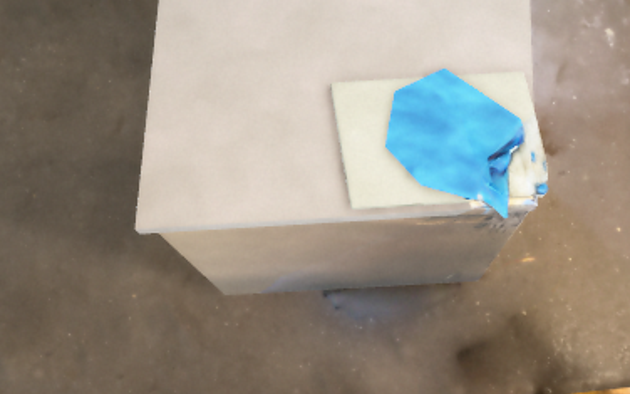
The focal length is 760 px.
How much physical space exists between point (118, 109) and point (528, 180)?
1.15 m

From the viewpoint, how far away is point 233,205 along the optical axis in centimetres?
115.8

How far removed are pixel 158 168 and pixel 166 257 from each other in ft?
2.13

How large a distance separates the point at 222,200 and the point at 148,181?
0.388 feet

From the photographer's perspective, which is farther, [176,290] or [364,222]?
[176,290]

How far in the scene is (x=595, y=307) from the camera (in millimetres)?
1688

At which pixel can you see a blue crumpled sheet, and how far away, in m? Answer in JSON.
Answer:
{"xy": [448, 131], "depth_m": 1.151}

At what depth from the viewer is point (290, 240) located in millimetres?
1296

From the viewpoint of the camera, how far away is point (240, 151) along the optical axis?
3.885 ft

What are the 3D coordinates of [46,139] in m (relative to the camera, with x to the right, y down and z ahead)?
(-0.657, -0.138, 1.913)

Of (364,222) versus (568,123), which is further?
(568,123)

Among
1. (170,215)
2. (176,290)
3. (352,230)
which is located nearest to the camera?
(170,215)

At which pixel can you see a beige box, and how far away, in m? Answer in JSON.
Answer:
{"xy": [215, 163], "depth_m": 1.181}

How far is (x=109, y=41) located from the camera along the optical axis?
1986 mm

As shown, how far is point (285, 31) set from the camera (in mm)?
1243

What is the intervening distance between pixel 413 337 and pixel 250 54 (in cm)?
78.5

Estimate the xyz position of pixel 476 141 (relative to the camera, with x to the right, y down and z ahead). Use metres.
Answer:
(0.244, -0.083, 1.139)

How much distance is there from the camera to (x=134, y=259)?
5.916 ft

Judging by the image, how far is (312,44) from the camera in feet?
4.04
